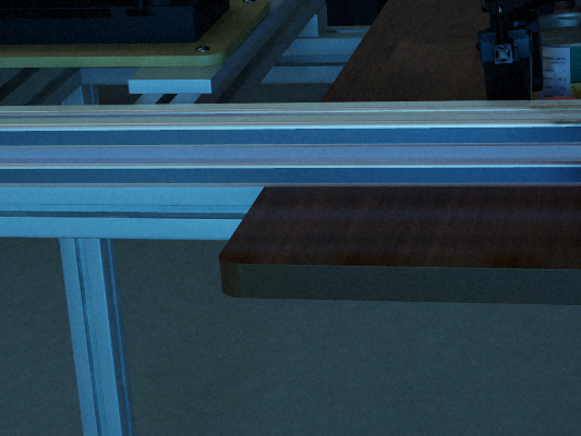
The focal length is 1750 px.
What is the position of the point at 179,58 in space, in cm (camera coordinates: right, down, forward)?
(-6.8, -9.7, 106.9)

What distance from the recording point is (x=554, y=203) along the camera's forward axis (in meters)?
0.94

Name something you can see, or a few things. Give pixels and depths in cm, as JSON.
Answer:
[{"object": "container", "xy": [575, 24], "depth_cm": 110.0}]

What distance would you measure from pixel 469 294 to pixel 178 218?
26.7 centimetres

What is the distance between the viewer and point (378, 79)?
1186 millimetres

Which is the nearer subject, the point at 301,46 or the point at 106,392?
the point at 301,46

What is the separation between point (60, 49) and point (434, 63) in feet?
0.88

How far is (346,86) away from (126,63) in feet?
0.55

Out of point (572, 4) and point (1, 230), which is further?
point (572, 4)

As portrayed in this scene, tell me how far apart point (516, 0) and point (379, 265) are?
0.20m

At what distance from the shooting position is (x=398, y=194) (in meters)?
0.97

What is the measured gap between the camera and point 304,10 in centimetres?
132.5

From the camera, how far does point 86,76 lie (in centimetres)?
143.0

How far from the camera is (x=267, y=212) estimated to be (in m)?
0.96

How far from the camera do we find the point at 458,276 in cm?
86.5

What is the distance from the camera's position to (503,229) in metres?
0.91

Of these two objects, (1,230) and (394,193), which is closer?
(394,193)

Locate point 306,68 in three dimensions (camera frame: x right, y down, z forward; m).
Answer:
(0.013, -0.119, 1.387)
